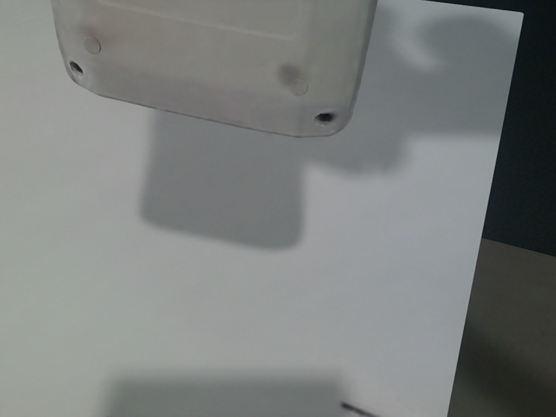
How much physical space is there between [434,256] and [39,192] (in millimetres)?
232

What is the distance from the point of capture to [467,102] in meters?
0.384

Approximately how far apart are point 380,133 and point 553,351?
90.6cm

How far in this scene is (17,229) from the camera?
322mm

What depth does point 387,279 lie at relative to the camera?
285mm

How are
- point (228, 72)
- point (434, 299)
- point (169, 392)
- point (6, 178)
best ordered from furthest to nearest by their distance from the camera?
point (6, 178), point (434, 299), point (169, 392), point (228, 72)

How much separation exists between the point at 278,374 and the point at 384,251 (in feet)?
0.289

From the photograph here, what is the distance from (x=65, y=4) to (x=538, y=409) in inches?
42.44

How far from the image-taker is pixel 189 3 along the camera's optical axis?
0.140 meters

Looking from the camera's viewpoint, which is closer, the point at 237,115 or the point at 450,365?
the point at 237,115

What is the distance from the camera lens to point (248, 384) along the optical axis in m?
0.249

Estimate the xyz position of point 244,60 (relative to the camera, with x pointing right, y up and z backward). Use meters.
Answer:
(-0.009, 0.038, -0.146)

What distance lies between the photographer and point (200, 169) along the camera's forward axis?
350 mm

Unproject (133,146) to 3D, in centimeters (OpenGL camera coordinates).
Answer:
(-9.3, 4.0, -36.8)

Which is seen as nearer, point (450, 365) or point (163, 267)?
point (450, 365)

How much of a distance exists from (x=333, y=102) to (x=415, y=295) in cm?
15.3

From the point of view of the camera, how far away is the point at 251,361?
257 mm

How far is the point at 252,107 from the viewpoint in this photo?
0.155 metres

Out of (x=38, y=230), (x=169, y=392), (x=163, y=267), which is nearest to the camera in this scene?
(x=169, y=392)

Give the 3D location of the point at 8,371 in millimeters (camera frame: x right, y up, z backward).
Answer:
(-123, -74, -259)

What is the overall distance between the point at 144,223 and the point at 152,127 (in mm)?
89

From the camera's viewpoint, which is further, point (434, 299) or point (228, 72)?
point (434, 299)

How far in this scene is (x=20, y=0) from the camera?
52.8 centimetres
